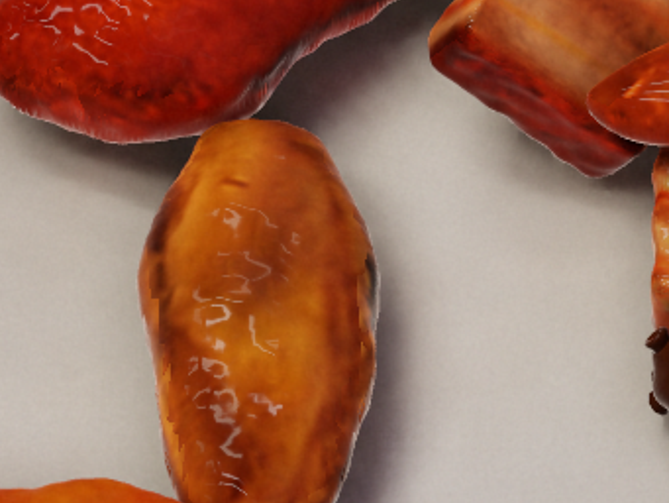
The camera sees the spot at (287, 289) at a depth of 0.649 metres.
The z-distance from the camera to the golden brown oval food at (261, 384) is 0.640 metres.
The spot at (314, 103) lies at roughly 0.694 metres from the camera.
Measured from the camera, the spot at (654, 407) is 0.652 metres away.
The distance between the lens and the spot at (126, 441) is 0.659 metres.
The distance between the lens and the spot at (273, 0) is 0.675 metres.
